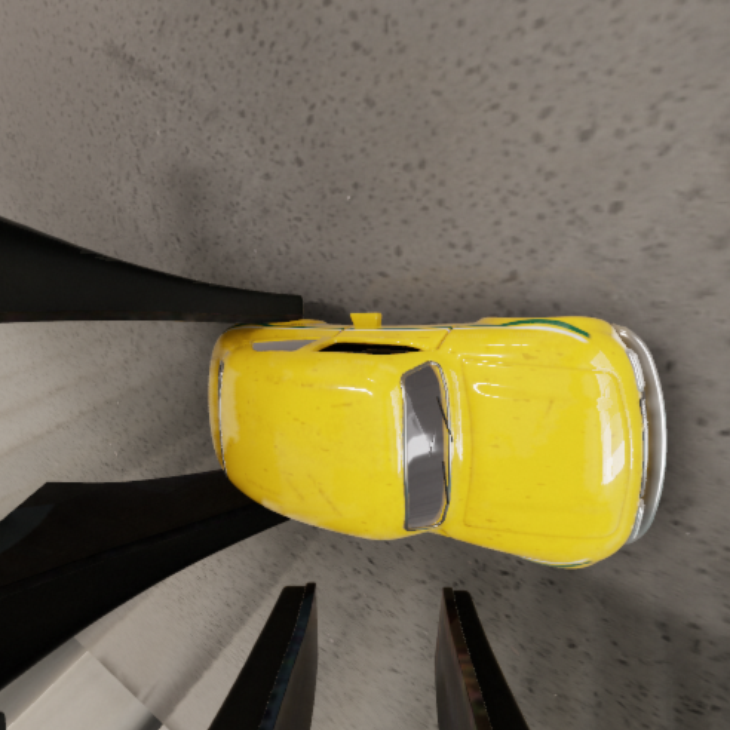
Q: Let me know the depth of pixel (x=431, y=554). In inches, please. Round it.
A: 5
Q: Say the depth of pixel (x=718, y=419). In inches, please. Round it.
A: 3
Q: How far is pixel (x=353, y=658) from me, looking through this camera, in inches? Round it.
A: 8
